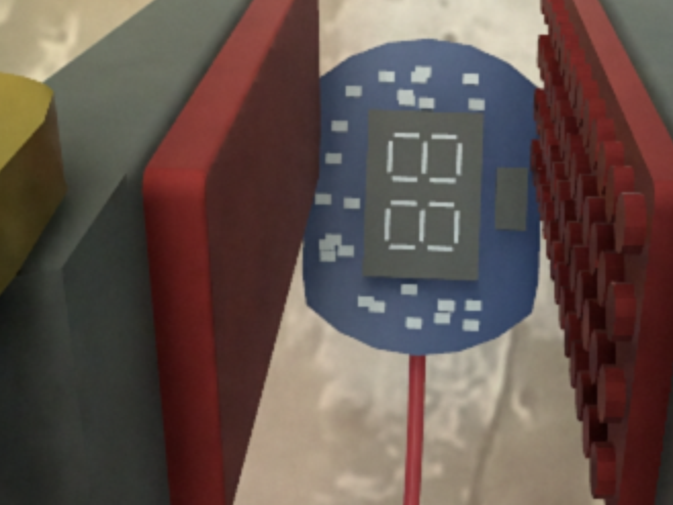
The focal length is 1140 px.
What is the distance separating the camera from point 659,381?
0.06 m

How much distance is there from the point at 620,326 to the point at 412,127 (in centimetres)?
5.4

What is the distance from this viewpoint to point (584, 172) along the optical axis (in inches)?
2.97

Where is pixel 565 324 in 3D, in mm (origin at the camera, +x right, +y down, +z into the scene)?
(16, 5, 79)

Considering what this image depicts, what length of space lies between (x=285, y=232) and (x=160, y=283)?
3.0 centimetres

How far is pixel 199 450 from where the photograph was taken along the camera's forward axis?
0.06 metres

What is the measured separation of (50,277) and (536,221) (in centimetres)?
7.3

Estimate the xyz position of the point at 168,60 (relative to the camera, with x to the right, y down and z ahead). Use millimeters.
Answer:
(-10, -12, 70)

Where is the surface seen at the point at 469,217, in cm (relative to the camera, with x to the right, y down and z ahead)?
(1.3, -0.3, 10.9)

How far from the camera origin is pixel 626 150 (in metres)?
0.06

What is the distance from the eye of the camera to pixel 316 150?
0.11m

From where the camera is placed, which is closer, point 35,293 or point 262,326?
point 35,293

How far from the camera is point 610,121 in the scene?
67 mm

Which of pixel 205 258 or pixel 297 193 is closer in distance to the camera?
pixel 205 258

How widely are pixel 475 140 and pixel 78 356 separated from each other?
2.70 inches

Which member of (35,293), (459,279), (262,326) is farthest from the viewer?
(459,279)

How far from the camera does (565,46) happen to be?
8.4cm

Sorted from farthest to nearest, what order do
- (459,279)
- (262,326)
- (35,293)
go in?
(459,279)
(262,326)
(35,293)

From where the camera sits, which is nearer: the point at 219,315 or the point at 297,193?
the point at 219,315

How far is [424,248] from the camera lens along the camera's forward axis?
0.11 metres

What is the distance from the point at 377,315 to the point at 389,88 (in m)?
0.02

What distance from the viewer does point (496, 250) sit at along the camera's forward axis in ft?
0.36
